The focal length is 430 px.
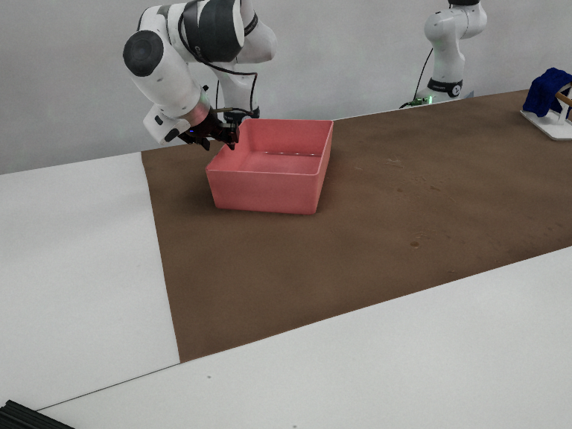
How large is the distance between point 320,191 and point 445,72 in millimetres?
923

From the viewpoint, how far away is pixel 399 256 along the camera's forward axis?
0.78 meters

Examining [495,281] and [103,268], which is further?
[103,268]

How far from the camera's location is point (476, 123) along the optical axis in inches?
52.26

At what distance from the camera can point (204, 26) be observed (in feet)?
2.25

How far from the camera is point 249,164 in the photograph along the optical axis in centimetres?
112.1

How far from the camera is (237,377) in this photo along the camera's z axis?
1.878 ft

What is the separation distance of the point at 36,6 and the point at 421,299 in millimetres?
1559

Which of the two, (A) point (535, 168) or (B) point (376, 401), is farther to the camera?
(A) point (535, 168)

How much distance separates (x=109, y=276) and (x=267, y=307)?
299mm

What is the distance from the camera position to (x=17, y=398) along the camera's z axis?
55.7cm

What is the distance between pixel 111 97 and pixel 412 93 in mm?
1398

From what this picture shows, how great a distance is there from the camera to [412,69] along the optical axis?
2053 mm

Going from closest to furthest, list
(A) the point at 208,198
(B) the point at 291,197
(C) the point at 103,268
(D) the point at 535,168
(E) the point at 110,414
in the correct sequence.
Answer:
(E) the point at 110,414 < (C) the point at 103,268 < (B) the point at 291,197 < (A) the point at 208,198 < (D) the point at 535,168

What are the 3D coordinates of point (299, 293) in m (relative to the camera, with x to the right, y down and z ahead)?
(0.022, 0.130, 0.705)

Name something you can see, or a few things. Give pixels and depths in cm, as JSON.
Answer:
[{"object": "pink box", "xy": [295, 181], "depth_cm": 86.1}, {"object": "blue towel", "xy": [550, 82], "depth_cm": 125.5}]

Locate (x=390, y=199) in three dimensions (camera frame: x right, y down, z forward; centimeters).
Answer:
(23.3, -3.2, 94.9)

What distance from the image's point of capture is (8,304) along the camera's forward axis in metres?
0.71
